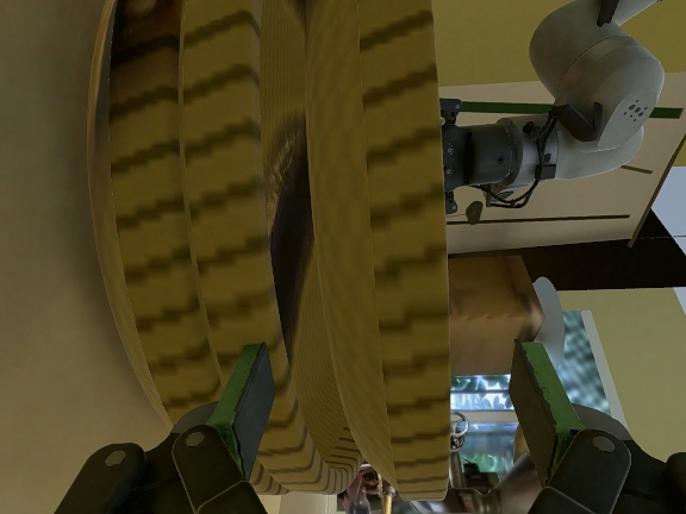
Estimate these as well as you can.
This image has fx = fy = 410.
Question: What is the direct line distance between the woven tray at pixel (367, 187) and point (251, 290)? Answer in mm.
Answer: 53 mm

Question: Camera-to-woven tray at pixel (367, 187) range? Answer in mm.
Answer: 135 mm

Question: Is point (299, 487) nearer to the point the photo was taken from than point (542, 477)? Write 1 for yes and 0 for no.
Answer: 0

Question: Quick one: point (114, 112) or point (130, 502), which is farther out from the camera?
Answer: point (114, 112)

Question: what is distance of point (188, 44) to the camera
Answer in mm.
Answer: 139 mm

